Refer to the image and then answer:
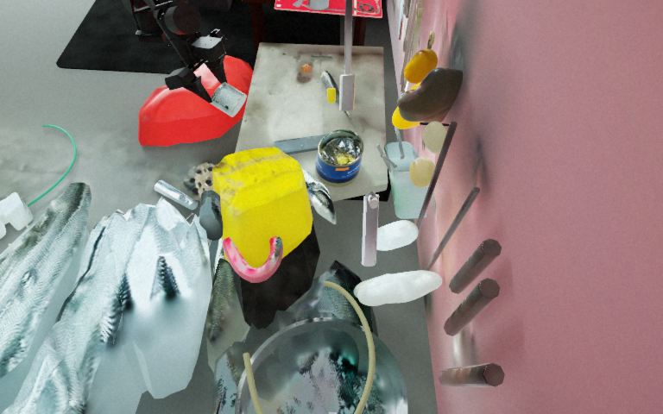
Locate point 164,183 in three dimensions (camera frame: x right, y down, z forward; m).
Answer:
(-0.409, -0.058, 1.059)

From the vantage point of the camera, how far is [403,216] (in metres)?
0.912

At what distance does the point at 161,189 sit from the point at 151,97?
11.59 inches

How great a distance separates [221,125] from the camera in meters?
1.164

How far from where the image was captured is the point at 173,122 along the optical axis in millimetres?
1133

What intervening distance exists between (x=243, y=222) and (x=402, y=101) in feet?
1.136

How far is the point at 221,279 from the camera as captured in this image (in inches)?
33.85

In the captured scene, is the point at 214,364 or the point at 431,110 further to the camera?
the point at 214,364

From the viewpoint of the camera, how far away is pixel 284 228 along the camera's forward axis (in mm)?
815

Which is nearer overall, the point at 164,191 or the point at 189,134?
the point at 164,191

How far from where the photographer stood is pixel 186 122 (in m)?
1.138

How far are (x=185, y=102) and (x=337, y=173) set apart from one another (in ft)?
1.707

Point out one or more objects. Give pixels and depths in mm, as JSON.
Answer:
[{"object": "blue grease tin", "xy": [345, 152], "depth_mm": 895}]

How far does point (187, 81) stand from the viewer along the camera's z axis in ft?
3.074

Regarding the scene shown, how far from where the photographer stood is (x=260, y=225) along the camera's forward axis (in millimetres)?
790

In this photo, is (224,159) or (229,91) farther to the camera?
(229,91)

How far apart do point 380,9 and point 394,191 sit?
0.623 metres

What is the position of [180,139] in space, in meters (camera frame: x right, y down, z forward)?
(-0.399, -0.180, 1.145)
